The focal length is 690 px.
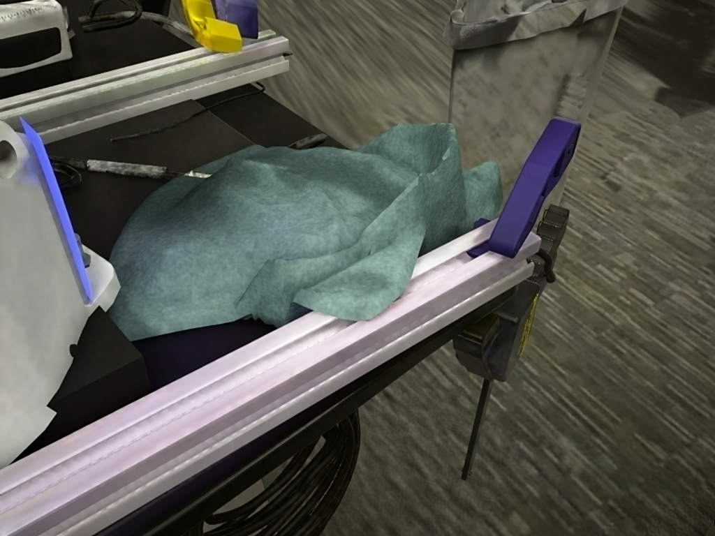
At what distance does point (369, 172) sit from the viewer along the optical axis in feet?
1.254

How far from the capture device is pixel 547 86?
5.168 ft

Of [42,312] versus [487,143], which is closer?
[42,312]

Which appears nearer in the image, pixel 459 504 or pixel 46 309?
pixel 46 309

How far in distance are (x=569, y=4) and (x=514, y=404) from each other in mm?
849

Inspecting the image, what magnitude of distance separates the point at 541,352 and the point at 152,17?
1202mm

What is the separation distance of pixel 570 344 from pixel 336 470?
124.6cm

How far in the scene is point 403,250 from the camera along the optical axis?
316 mm

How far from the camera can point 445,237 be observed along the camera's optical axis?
0.372 m

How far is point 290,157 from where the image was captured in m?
0.398

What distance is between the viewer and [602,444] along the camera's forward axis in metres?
1.354

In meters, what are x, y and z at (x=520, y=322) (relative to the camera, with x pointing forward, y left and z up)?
(0.398, -0.095, -0.032)

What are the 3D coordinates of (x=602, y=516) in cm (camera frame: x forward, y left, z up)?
(123.4, -44.2, -44.7)

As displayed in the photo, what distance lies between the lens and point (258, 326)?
317 mm

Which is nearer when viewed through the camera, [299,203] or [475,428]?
[299,203]

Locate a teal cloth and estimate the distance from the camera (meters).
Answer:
[243, 227], 0.342 meters

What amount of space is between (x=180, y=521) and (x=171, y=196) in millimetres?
188

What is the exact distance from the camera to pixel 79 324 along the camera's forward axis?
0.275m
